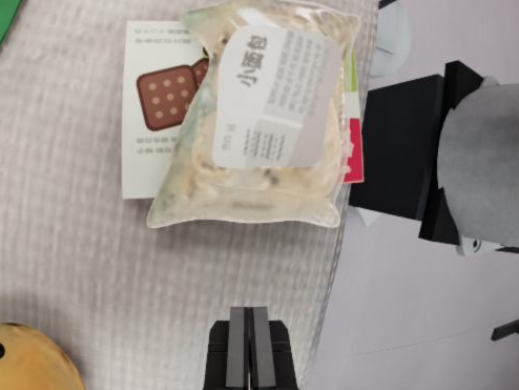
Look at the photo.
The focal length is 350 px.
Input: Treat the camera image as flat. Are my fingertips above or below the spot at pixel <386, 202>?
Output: below
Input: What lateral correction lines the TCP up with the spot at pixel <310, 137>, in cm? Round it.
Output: 3 centimeters to the right
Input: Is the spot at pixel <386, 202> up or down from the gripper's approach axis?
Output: down
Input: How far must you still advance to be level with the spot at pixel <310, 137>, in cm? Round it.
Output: ~7 centimeters
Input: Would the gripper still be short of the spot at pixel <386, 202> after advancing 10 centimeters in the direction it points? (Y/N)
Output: Y
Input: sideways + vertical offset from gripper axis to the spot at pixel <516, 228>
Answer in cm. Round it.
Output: 22 centimeters to the right; 3 centimeters down
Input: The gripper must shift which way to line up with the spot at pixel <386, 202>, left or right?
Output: right
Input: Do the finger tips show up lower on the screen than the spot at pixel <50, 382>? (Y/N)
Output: N
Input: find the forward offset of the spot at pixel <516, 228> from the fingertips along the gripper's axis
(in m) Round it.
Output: ~0.09 meters
